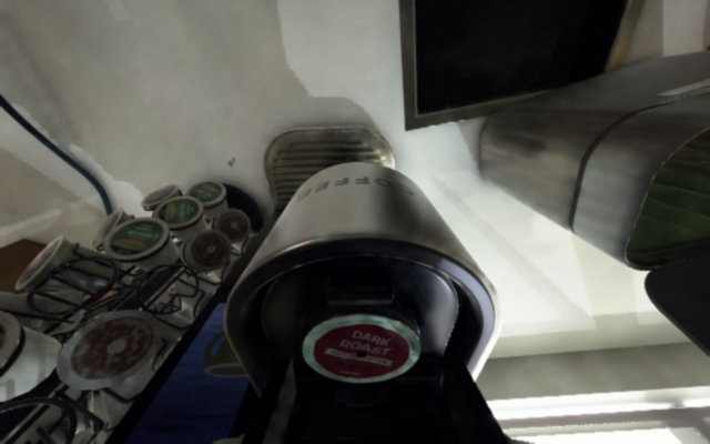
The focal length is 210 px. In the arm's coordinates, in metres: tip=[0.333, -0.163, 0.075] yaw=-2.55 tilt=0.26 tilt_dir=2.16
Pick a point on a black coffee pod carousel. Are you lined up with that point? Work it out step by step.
Black coffee pod carousel: pixel (156, 281)
Spot straight below the gripper: (364, 297)
Error right in the image ~ -0.243 m
Error up in the image ~ -0.080 m, ignoring height (the point only appears above the landing spot because of the viewpoint)
Image right, in the arm's axes = (cos(yaw), sin(yaw)) = (cos(-2.55), sin(-2.55)) = (-0.830, -0.558)
Image up, in the arm's axes = (-sin(yaw), cos(yaw)) = (0.558, -0.830)
Move = error right * image right + error up * image up = -0.243 * (-0.830, -0.558) + (-0.080) * (0.558, -0.830) = (0.157, 0.202) m
New position = tip + move = (0.333, -0.163) + (0.157, 0.202) = (0.490, 0.039) m
Length of the move = sqrt(0.157**2 + 0.202**2) = 0.256 m
Lined up (within 0.02 m)? 0.256 >= 0.02, so no
